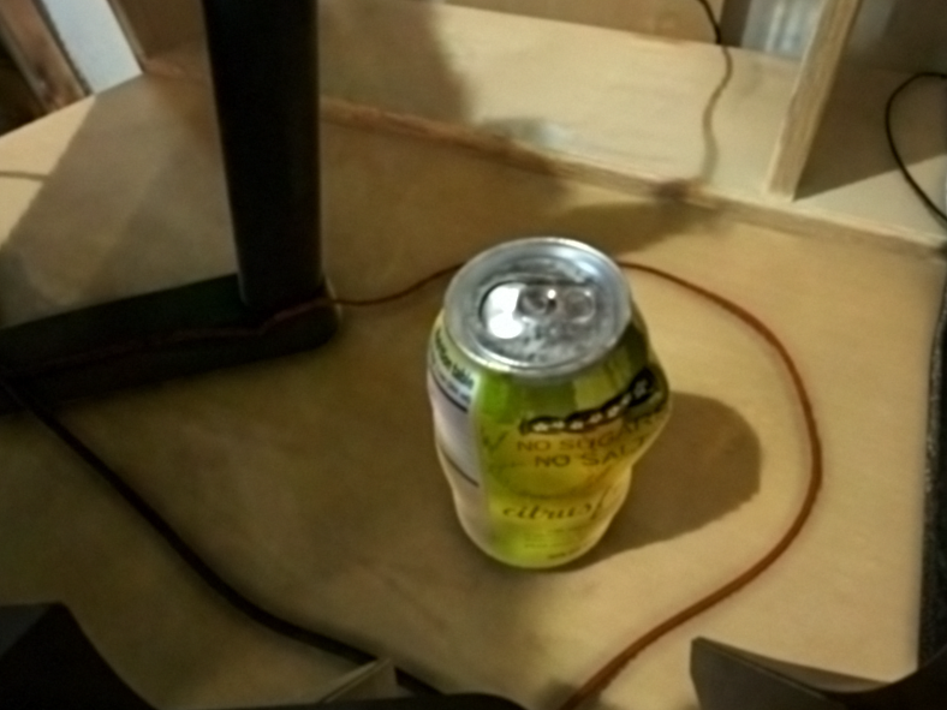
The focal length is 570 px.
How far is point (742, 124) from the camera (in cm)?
44.0
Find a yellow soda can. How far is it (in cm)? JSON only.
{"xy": [534, 334], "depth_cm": 15.9}
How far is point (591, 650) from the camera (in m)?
0.206
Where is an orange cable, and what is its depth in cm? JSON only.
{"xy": [803, 513], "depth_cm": 23.7}
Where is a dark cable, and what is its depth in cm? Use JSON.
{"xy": [190, 556], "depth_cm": 22.7}
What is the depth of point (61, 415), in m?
0.282
